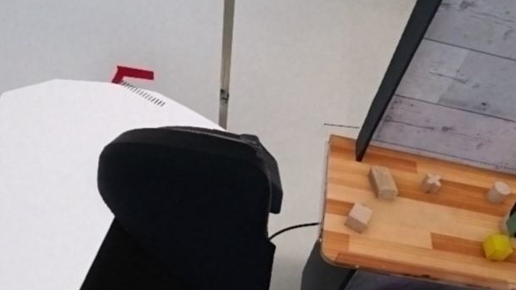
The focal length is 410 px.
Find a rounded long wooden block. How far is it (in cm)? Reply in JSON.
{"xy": [378, 177], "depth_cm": 67.2}
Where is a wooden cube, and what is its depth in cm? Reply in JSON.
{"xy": [359, 219], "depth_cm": 60.5}
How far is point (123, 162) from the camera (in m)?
0.583
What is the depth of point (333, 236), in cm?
61.1
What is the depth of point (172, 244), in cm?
55.6
